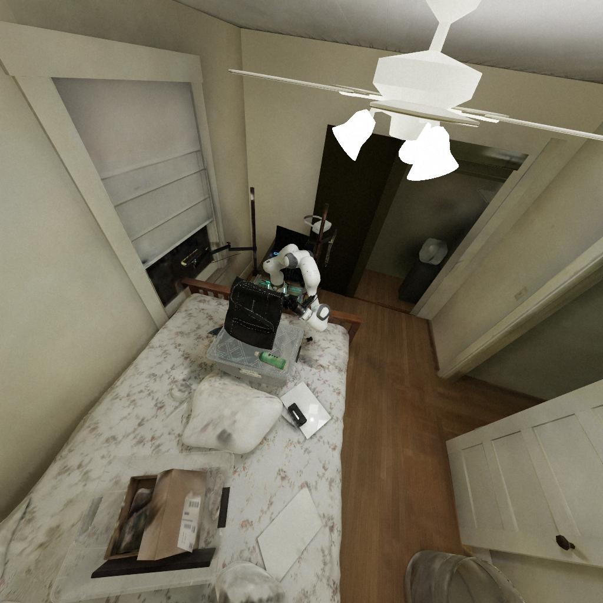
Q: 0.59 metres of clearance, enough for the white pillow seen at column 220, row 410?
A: yes
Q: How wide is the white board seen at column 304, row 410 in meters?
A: around 0.20 metres
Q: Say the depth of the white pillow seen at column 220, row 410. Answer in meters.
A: around 1.23 metres
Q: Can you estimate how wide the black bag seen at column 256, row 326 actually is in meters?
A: around 0.32 metres
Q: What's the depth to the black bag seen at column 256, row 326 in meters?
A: around 1.34 metres
